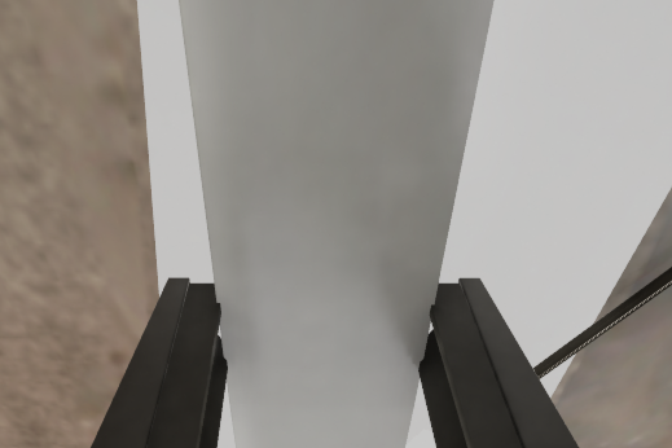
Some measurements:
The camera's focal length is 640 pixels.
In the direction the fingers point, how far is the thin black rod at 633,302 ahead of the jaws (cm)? 1.5 cm
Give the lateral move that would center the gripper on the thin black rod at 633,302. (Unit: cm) right: 7.9 cm
